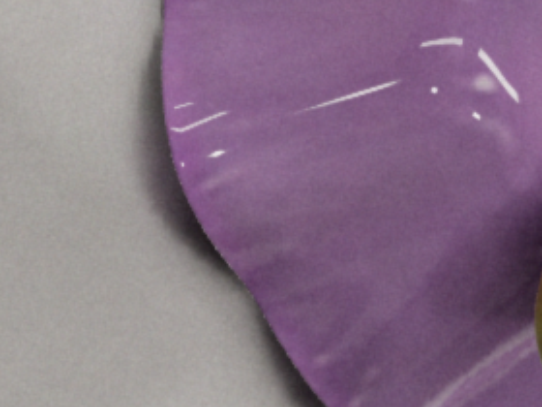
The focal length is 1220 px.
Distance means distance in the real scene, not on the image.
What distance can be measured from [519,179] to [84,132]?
3.71 inches

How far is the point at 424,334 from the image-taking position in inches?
11.00

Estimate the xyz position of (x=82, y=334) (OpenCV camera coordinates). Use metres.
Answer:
(-0.040, 0.028, 0.259)

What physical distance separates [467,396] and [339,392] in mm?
45

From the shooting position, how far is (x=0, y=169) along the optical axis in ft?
0.82

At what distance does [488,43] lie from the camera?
0.26 m

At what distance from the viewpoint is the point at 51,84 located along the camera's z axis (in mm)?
260

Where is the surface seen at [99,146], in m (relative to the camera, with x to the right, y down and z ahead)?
(-0.037, -0.012, 0.266)

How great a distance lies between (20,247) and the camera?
251mm

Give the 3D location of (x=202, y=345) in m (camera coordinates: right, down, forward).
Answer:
(-0.016, 0.033, 0.278)

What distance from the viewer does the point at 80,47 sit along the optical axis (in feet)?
0.87

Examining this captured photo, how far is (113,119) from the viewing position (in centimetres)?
26.9

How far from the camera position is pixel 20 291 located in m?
0.25

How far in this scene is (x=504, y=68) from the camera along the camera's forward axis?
0.26 meters

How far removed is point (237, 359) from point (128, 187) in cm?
4.9

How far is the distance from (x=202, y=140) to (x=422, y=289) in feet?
0.20
